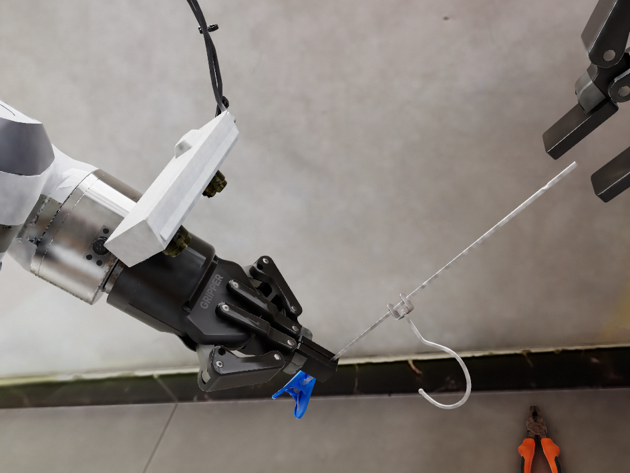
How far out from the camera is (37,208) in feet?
1.19

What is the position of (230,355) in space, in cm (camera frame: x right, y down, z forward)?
(-5.9, 8.3, 39.4)

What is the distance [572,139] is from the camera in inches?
10.93

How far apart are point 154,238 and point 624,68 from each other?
25.1cm

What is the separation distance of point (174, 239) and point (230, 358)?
0.10m

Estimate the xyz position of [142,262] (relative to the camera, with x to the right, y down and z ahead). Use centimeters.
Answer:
(-11.7, 1.8, 38.5)

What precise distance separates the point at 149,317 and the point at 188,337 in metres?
0.03

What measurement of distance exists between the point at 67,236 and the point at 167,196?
0.09m

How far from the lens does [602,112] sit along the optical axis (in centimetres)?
26.6

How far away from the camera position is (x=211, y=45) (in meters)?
0.48

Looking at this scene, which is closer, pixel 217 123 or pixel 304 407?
pixel 217 123

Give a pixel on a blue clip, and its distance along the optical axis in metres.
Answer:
[301, 390], 0.482 metres

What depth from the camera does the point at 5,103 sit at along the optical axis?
359mm

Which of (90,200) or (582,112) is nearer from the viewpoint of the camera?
(582,112)

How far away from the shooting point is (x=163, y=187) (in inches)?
13.49

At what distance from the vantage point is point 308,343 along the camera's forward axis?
441mm

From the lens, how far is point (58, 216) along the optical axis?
1.209 ft

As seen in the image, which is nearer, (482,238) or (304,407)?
(482,238)
